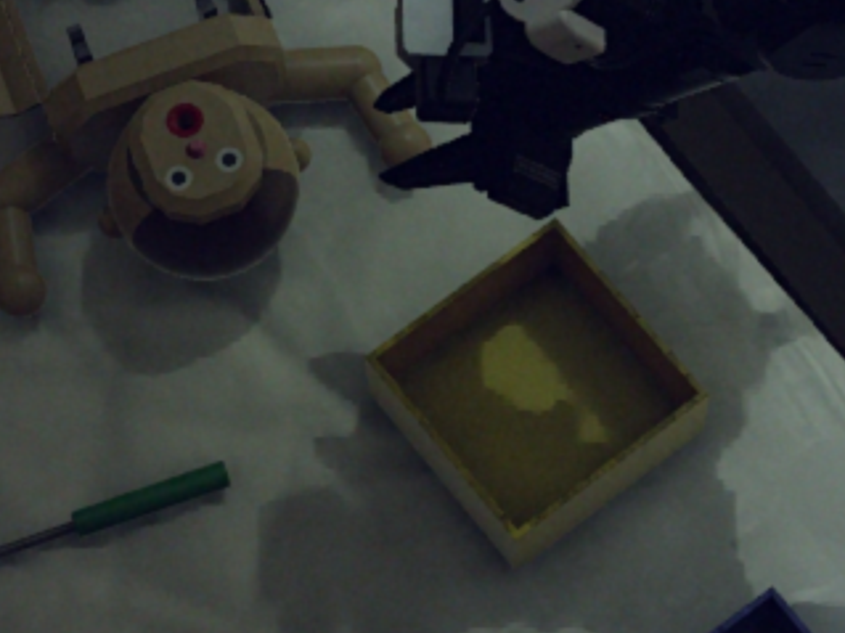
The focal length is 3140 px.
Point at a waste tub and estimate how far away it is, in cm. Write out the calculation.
Position in the image: (562, 366)
Opposite edges: (455, 291), (620, 492)
Apparent size = sqrt((620 - 455)^2 + (492 - 291)^2) = 260 px
Real size ≈ 13.7 cm
Distance from the camera = focal length * real size / apparent size = 3140 * 13.7 / 260 = 165.5 cm
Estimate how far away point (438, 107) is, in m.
1.432
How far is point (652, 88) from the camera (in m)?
1.462
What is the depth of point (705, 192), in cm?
236.6
